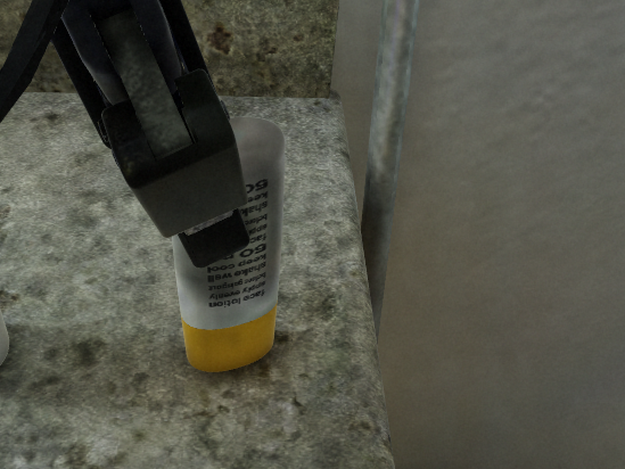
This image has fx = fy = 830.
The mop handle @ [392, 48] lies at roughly 403 mm from the camera.
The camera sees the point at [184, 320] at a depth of 329 mm.
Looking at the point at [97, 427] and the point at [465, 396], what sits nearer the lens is the point at [97, 427].
